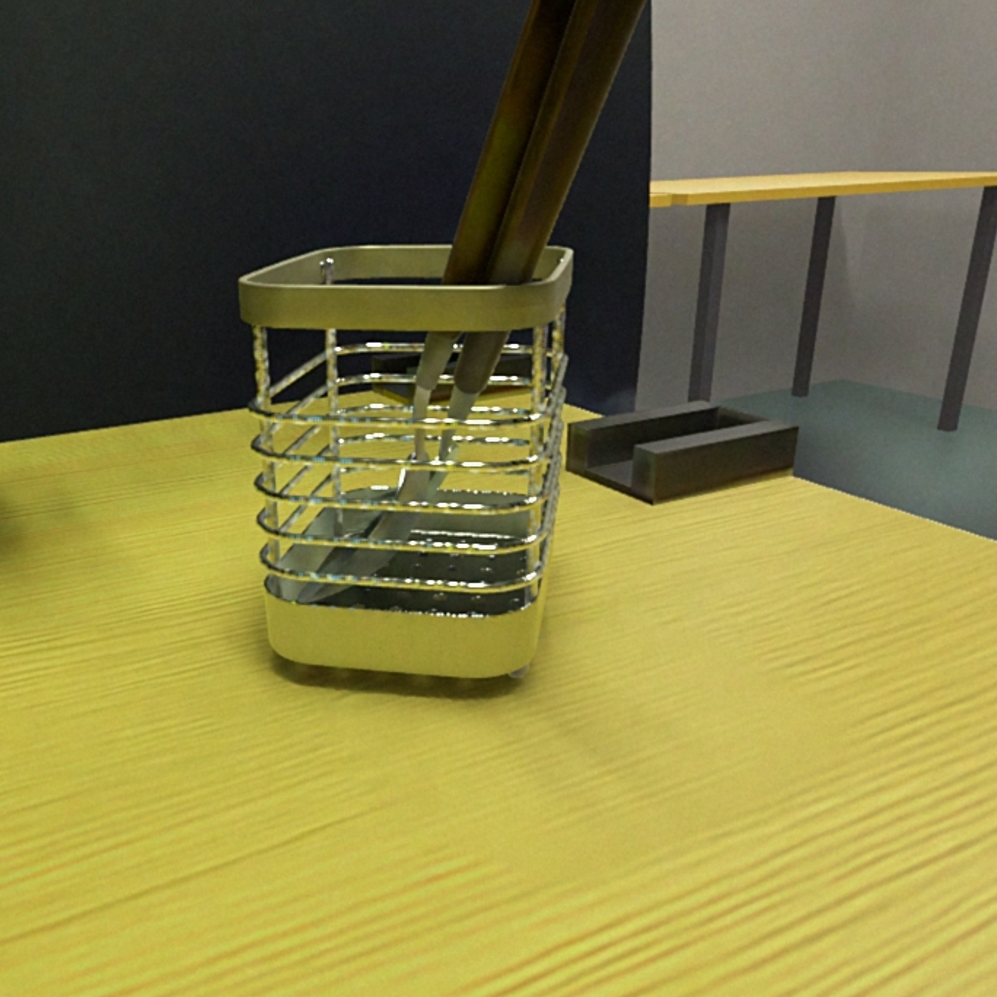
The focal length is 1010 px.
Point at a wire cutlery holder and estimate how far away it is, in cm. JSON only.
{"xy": [443, 611], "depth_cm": 28.7}
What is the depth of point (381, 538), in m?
0.26
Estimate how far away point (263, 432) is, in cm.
25.8
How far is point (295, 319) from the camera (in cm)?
22.9
